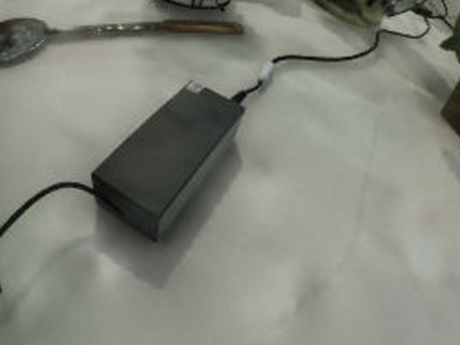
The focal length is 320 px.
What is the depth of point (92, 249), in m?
0.171
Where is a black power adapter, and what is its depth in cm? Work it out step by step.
Position in the image: (157, 146)
Endpoints: (135, 129), (202, 179)
Apparent size = √((202 − 135)² + (179 − 129)²) = 84 px
Real size ≈ 5.1 cm
Distance from the camera = focal length × real size ÷ apparent size = 320 × 5.1 ÷ 84 = 19.4 cm
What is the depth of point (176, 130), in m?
0.198
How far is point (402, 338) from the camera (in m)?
0.182
